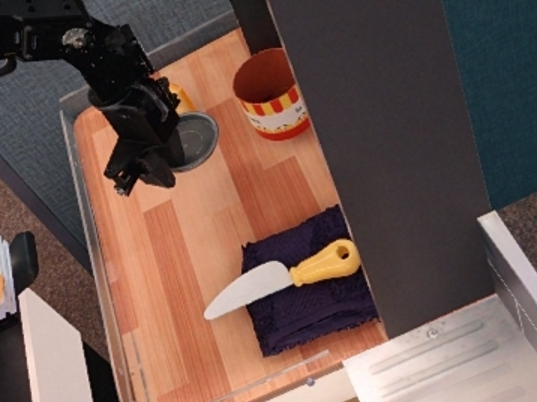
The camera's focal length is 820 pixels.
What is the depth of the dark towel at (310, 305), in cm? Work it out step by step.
True size ≈ 4.5 cm
Endpoints: (303, 283), (320, 337)
Size in the image = √((320 − 303)² + (337 − 283)²) = 57 px
Depth = focal length × true size / size in the image = 820 × 4.5 / 57 = 64.7 cm
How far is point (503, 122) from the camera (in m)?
1.077
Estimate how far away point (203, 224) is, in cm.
72.6
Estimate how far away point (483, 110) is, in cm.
105.5
